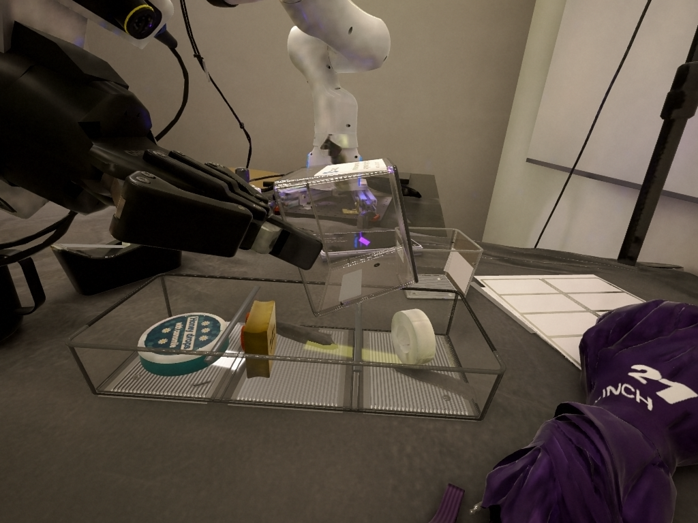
What distance is the clear plastic container at (337, 198) from the camera at?
[A] 0.201 meters
[B] 0.326 meters
A
What distance is the small yellow block at (264, 341) from the camera at?
[A] 0.274 meters
[B] 0.543 meters
[C] 1.076 meters
A
What distance is the black tape dispenser at (110, 259) from the camera at?
[A] 0.417 meters
[B] 0.741 meters
A
